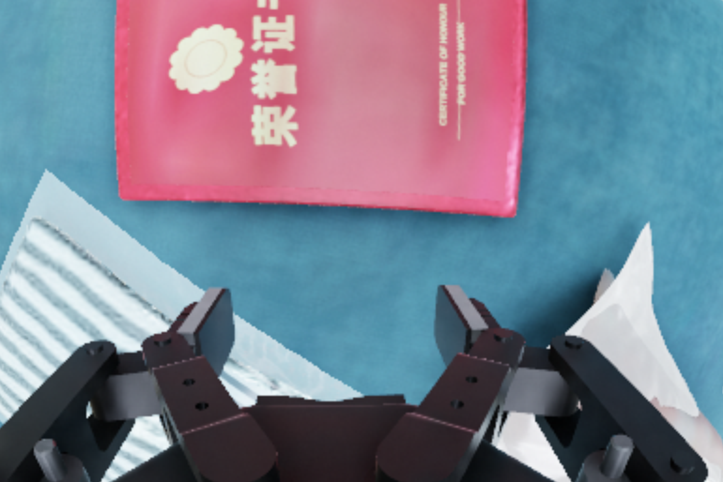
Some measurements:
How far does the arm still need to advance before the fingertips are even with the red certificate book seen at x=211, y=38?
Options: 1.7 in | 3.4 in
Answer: 3.4 in
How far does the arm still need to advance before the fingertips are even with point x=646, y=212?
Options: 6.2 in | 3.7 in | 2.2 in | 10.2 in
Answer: 3.7 in
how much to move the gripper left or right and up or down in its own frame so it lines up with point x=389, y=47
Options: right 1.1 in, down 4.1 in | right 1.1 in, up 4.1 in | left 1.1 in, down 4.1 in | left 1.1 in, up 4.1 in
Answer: right 1.1 in, up 4.1 in
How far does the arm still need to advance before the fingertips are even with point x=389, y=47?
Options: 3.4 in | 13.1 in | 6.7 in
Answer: 3.4 in
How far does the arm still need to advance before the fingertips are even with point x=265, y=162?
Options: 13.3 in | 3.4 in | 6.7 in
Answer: 3.4 in
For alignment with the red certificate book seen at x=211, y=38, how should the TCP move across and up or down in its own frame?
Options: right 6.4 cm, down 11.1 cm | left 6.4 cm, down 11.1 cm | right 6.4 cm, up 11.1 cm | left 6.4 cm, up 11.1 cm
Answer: left 6.4 cm, up 11.1 cm
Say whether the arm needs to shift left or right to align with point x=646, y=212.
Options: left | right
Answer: right
